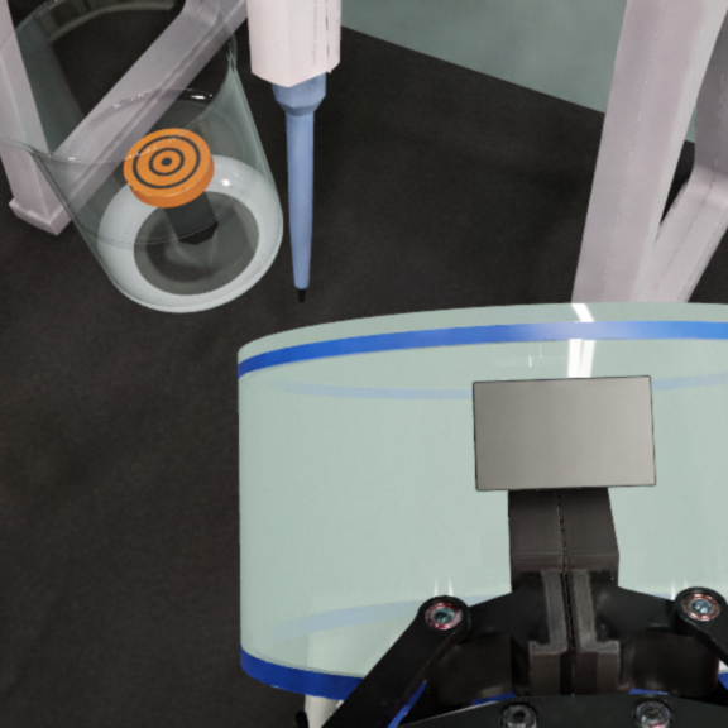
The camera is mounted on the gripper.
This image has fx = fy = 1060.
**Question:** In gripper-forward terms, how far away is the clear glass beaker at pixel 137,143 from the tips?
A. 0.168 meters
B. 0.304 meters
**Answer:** B

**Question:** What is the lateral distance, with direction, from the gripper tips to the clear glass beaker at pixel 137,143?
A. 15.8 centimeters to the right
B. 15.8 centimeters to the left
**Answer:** B

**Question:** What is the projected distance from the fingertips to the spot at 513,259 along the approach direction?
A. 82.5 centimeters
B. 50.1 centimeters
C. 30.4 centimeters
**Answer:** C

